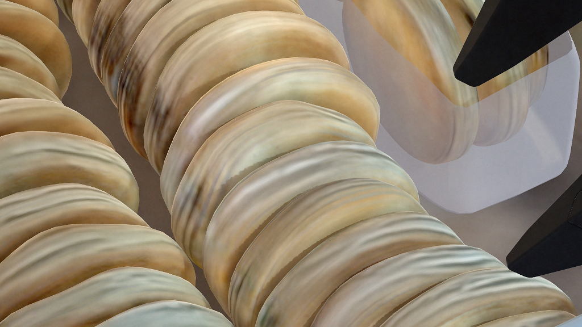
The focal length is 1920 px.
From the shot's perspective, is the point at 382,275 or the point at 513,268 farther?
the point at 382,275

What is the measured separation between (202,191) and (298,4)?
5.70 inches

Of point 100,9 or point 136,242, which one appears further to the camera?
point 100,9

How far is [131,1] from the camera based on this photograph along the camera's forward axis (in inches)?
34.73

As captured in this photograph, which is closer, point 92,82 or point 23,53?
point 23,53

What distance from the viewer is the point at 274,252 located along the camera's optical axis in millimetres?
770

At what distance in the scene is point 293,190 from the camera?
784mm

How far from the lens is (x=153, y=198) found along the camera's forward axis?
35.87 inches

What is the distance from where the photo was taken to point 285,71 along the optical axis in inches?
32.78

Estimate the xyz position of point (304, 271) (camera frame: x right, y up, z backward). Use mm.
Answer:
(6, -43, -761)

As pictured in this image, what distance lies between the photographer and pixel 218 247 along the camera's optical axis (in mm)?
790

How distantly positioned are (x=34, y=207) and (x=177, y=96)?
0.291 feet

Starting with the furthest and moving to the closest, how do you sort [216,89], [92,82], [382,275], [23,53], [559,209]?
[92,82], [23,53], [216,89], [382,275], [559,209]

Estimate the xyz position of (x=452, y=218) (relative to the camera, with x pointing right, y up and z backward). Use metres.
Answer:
(0.075, -0.026, -0.897)

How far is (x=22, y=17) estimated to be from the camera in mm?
898

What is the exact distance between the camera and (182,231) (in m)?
0.822

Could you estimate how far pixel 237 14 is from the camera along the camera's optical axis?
853mm

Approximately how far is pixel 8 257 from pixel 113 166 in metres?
0.075

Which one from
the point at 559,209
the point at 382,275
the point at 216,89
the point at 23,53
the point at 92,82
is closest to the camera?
the point at 559,209

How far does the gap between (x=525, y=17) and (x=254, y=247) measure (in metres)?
0.177

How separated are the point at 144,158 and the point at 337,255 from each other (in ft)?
0.642

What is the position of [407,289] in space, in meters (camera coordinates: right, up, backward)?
(0.045, -0.049, -0.748)

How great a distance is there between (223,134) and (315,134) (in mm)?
39
